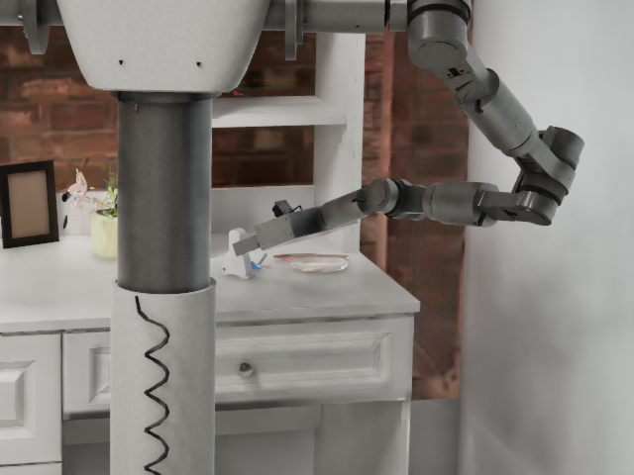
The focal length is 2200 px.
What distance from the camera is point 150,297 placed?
10.612 feet

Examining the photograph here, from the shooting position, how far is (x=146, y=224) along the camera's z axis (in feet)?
10.570

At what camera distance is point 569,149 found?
344.3 centimetres

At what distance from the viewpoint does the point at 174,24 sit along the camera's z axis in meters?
3.121

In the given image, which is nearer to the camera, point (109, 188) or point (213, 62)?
point (213, 62)

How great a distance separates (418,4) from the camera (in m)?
3.167

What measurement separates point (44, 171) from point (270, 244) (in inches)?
23.28

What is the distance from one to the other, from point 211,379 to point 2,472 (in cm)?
51.5

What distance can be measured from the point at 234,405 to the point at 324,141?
2.241 feet

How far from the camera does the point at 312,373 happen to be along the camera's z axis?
3.739 meters

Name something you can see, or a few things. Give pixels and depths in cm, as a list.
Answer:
- white lumpy disc (325, 260): 397.2 cm

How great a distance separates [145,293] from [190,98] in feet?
0.983

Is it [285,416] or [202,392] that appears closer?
[202,392]

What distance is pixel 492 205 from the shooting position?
3475 mm

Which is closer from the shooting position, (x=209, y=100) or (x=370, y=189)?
(x=209, y=100)

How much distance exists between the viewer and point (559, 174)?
3.426m

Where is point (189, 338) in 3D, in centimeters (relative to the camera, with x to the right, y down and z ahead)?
(-18.8, 15.0, 326.1)

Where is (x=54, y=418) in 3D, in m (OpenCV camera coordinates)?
(-0.433, 0.299, 3.643)
